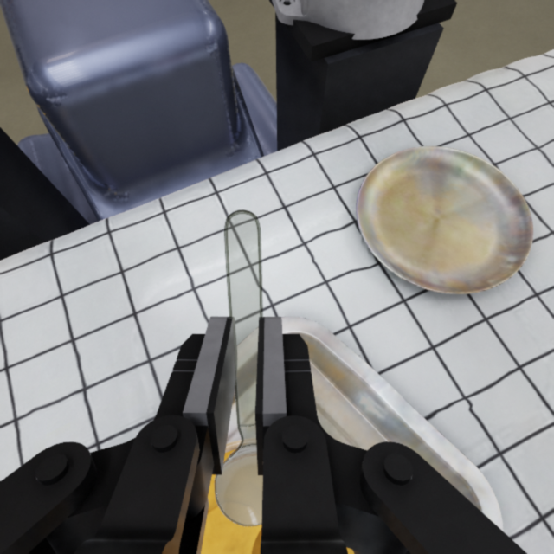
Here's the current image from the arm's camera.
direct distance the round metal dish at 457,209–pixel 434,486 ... 28.3 centimetres
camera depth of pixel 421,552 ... 5.5 centimetres
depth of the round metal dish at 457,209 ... 30.1 centimetres
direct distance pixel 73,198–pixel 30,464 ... 78.8 centimetres
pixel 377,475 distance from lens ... 6.4 centimetres
